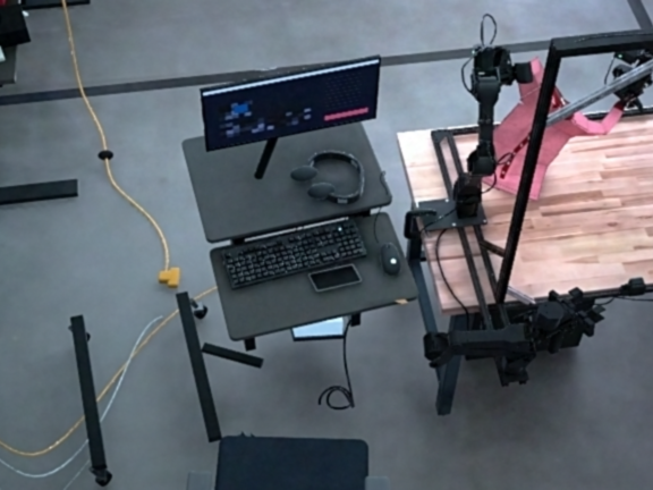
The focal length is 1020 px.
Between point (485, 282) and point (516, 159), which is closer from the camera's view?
point (485, 282)

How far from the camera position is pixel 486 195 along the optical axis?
347.8 centimetres

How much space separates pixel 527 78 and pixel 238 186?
98.0 centimetres

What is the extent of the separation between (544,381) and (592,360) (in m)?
0.222

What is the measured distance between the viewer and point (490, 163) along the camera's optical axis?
3041mm

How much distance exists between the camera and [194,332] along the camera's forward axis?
395.4 centimetres

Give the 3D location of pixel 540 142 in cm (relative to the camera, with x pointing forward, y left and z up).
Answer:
(261.5, -54.6, 26.2)

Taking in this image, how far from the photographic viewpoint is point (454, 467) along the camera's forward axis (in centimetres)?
375.3

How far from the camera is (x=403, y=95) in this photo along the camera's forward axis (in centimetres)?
494.1

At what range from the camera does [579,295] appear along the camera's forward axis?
116.61 inches

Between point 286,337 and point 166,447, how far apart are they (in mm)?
653

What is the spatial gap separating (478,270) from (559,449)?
0.929 meters

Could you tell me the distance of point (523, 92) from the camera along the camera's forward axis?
10.669 feet

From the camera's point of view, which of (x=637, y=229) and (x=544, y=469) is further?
(x=544, y=469)

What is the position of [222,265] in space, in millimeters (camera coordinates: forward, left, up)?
(3215, 327, -66)

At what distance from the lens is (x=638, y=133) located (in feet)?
11.994
